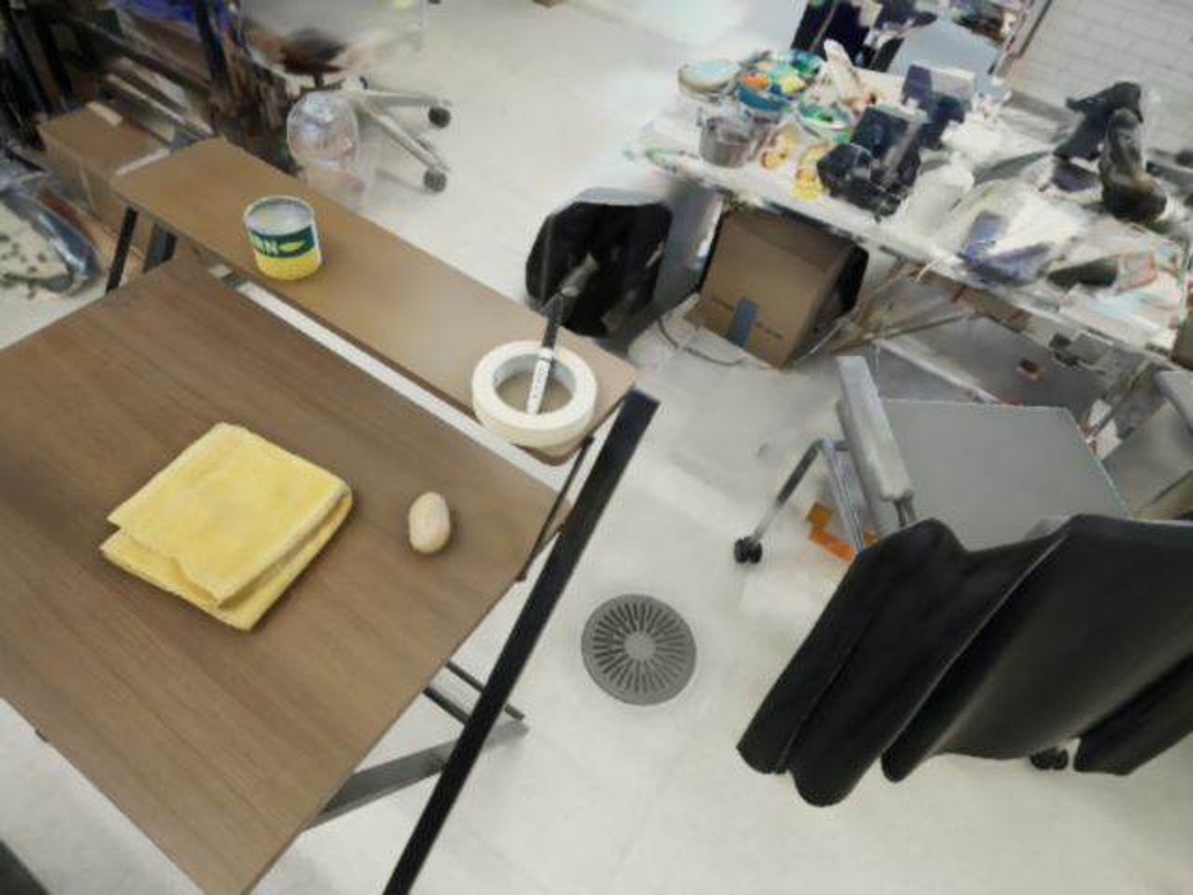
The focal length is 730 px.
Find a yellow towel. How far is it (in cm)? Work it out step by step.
Location: (269, 519)
Opposite edges: (183, 598), (266, 442)
Size in the image = sqrt((266 - 183)**2 + (598 - 442)**2) = 177 px
True size ~ 17.2 cm
Depth = focal length * true size / size in the image = 730 * 17.2 / 177 = 70.9 cm
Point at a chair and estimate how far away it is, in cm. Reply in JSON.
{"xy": [1093, 610], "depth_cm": 82.0}
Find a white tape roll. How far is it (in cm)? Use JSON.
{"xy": [550, 435], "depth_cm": 64.7}
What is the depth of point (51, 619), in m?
0.638
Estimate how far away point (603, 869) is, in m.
1.198
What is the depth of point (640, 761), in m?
1.311
